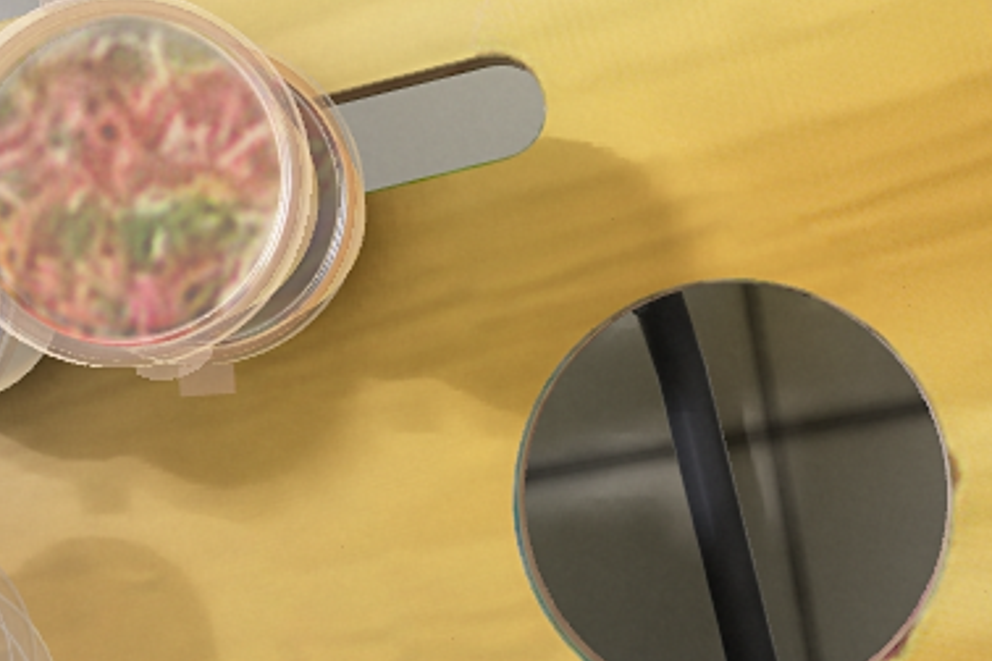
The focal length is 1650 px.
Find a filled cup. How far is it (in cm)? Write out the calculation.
Position in the image: (103, 226)
Edge pixels: (18, 337), (227, 23)
Apparent size = √((227 - 18)² + (337 - 23)²) = 377 px
Actual size ≈ 5.4 cm
Depth = focal length × actual size / apparent size = 1650 × 5.4 / 377 = 23.6 cm
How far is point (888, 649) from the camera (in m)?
0.301
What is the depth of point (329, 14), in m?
0.301
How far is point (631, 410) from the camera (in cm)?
52.2
